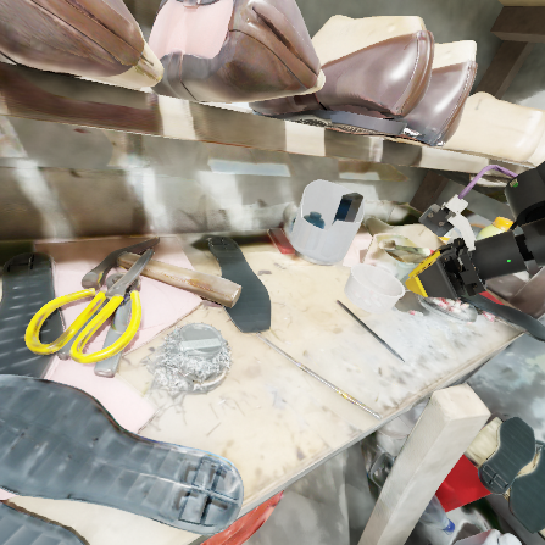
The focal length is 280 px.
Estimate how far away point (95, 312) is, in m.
0.326
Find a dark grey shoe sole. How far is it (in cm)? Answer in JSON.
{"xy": [254, 300], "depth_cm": 43.0}
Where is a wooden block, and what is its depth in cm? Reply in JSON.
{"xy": [440, 428], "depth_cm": 37.8}
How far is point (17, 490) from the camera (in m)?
0.199
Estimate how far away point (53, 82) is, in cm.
15.8
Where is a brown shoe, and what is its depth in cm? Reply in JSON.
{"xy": [200, 21], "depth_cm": 16.9}
